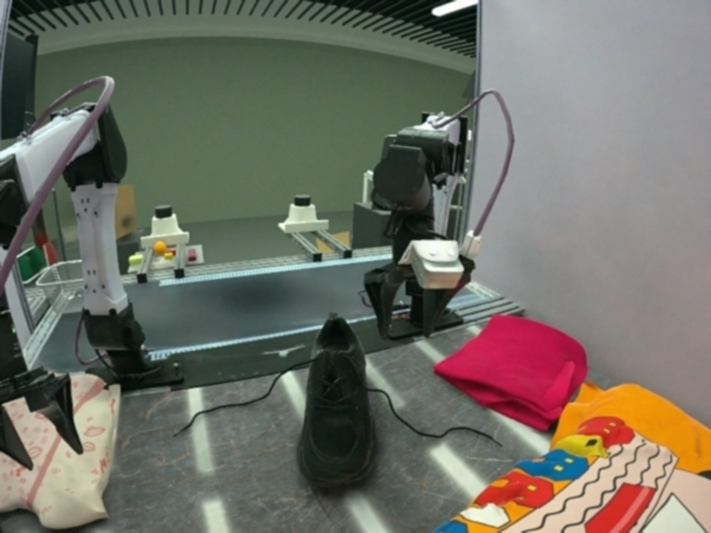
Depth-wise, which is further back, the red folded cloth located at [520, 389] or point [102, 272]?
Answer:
The red folded cloth located at [520, 389].
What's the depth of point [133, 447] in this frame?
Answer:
Roughly 15.0 inches.
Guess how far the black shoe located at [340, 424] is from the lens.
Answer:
Roughly 15.5 inches.
